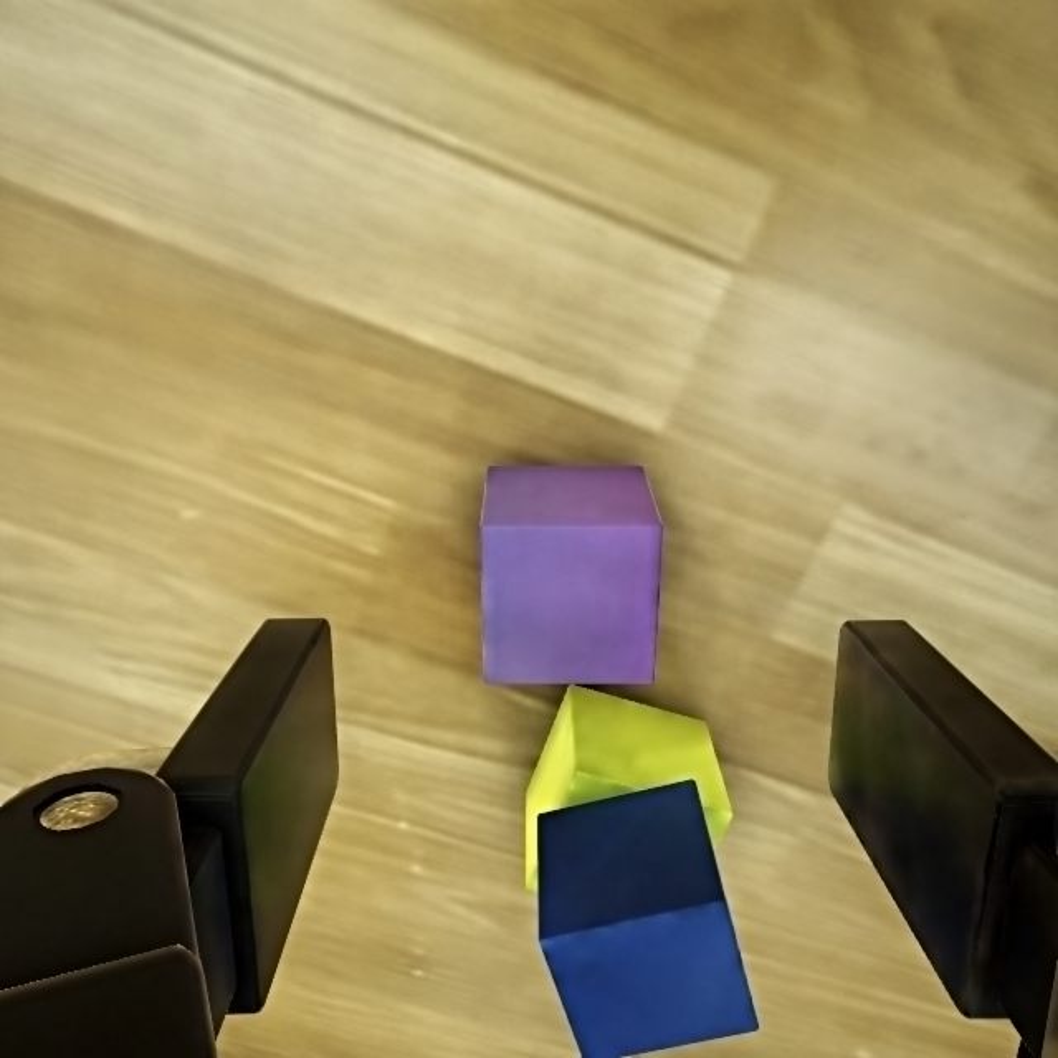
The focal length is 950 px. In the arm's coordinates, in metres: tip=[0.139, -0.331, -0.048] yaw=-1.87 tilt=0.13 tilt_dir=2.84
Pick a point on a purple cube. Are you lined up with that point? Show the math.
Purple cube: at (590, 605)
Going straight down, the gripper lands at: (574, 598)
Offset right in the image: about 0.003 m
Offset up in the image: about -0.001 m
Image right, in the arm's axes = (cos(yaw), sin(yaw)) = (cos(-1.87), sin(-1.87)) = (-0.295, -0.956)
Image up, in the arm's axes = (-sin(yaw), cos(yaw)) = (0.956, -0.295)
Move = offset right * image right + offset up * image up = 0.003 * (-0.295, -0.956) + (-0.001) * (0.956, -0.295) = (-0.002, -0.003) m
Target = tip + move = (0.139, -0.331) + (-0.002, -0.003) = (0.137, -0.334) m
Distance to move = sqrt((-0.002)^2 + (-0.003)^2) = 0.004 m
Lined up (within 0.02 m)? 0.004 < 0.02, so yes
